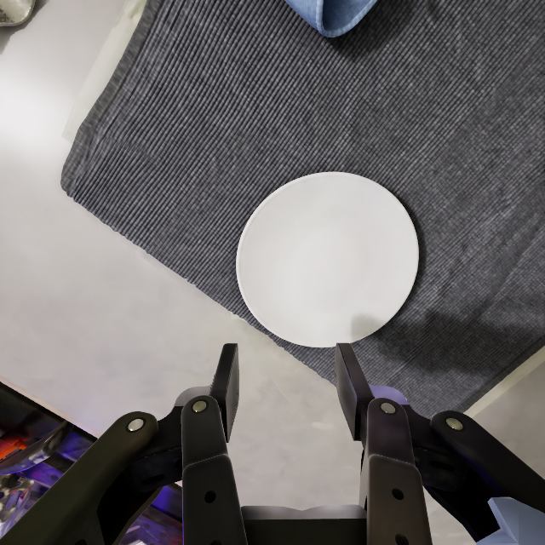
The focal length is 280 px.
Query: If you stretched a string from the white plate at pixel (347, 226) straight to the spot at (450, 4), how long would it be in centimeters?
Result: 14.9
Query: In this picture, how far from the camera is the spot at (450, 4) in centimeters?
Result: 17.4
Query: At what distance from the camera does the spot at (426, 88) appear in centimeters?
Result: 18.8
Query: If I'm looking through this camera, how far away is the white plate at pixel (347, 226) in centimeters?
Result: 21.1
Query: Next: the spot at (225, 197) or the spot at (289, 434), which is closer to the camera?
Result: spot at (225, 197)
